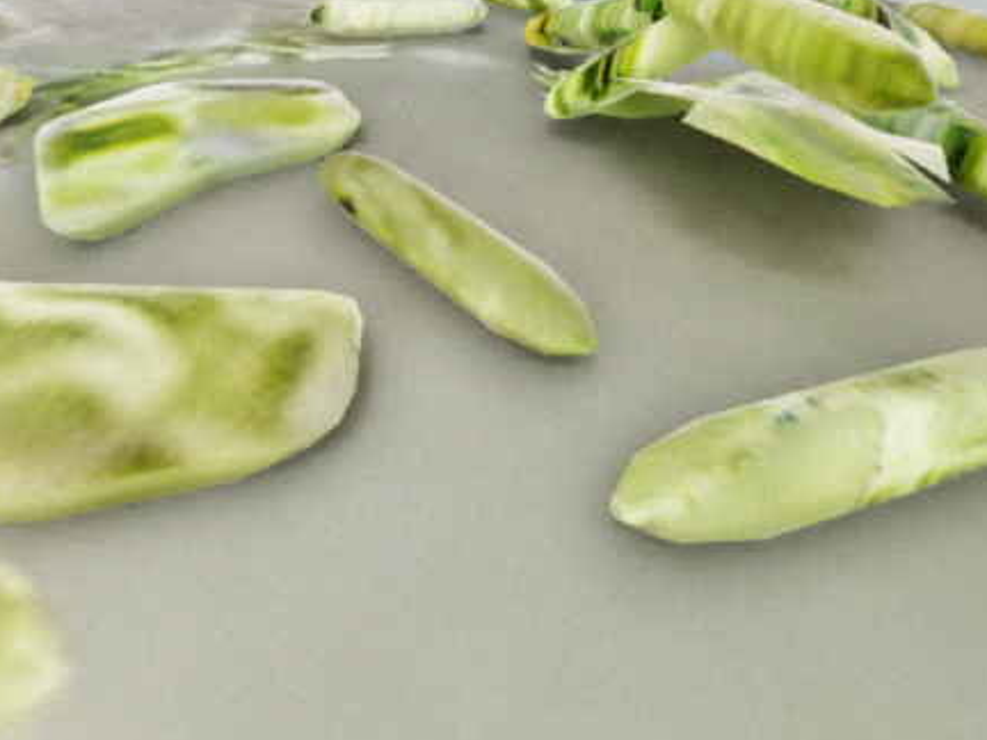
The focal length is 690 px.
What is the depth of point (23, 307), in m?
0.087
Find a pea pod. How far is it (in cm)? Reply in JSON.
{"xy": [490, 261], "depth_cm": 9.4}
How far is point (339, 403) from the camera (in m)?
0.078
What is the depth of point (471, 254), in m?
0.095
